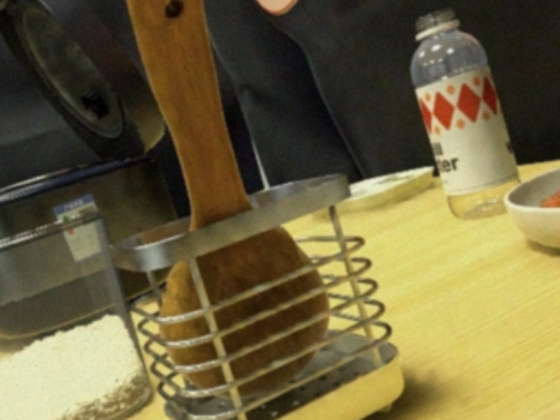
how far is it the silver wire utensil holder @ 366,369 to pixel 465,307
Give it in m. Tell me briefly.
Roughly 0.108 m in a straight line.
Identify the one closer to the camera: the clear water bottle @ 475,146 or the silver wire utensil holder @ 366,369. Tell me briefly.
The silver wire utensil holder, it seems.
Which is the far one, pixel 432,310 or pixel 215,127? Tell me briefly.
Pixel 432,310, I'd say.
